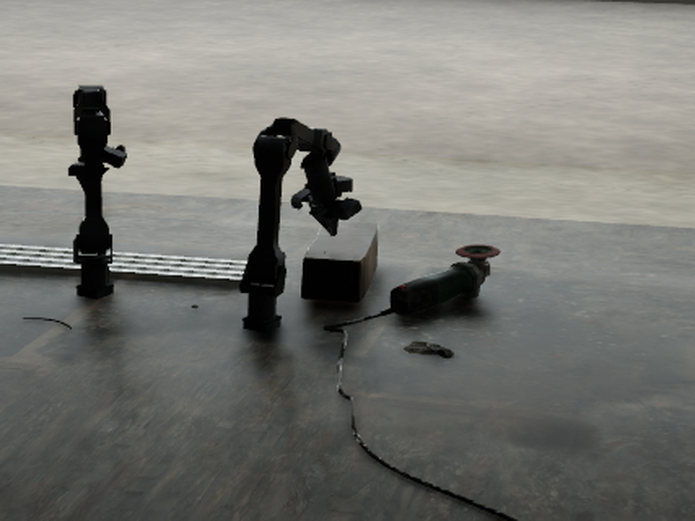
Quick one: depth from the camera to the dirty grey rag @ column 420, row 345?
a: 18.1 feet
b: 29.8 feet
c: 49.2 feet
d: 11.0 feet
d
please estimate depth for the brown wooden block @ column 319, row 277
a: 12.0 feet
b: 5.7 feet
a
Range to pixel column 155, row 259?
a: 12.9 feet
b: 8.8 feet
a
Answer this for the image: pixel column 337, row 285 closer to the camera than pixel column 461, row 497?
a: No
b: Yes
a
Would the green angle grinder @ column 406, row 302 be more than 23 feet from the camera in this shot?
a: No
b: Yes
a
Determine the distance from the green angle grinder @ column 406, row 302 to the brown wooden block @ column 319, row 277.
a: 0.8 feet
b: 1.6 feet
a
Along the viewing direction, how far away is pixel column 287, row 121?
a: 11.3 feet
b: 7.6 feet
a
